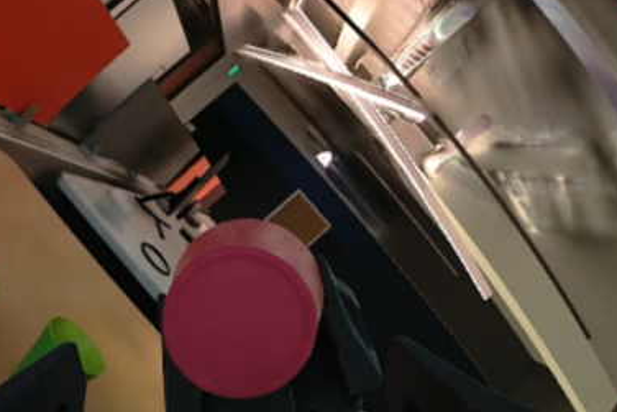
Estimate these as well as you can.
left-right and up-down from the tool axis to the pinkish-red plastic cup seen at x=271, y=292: Right by 0.012 metres, then down by 0.015 metres.
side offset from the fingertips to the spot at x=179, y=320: Left by 0.019 metres.
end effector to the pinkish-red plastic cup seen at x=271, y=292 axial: 0.051 metres.
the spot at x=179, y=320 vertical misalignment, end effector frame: Down by 0.024 metres.
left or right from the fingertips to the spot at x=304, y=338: Right.
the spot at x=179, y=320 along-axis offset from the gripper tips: 0.048 metres.
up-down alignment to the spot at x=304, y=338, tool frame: Down by 0.028 metres.
